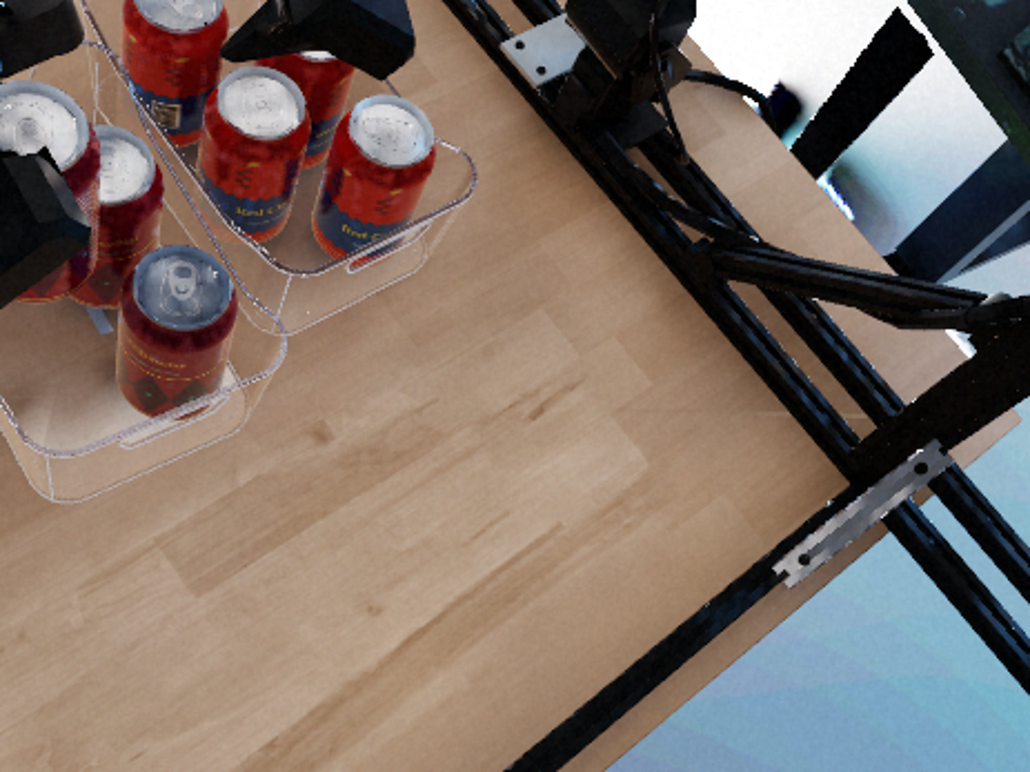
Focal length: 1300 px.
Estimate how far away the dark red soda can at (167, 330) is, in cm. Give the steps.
Real span ≈ 6.5 cm
Opposite edges: (118, 328), (233, 335)
Span in the image = √((233 - 118)² + (335 - 328)²) = 115 px
Distance = focal length · real span / span in the image = 1300 · 6.5 / 115 = 73.5 cm
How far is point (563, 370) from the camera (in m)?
0.93
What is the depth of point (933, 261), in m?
2.00
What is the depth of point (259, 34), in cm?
63.8
